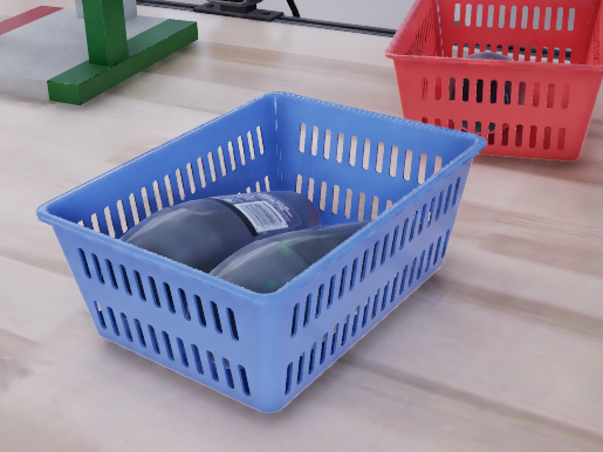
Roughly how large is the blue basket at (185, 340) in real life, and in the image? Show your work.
True size ≈ 17.1 cm
Edges: (100, 337), (486, 144)
Size in pixels = √((486 − 100)² + (337 − 144)²) = 432 px
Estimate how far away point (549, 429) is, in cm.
32.4
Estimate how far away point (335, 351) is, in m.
0.354
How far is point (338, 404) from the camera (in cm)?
34.1
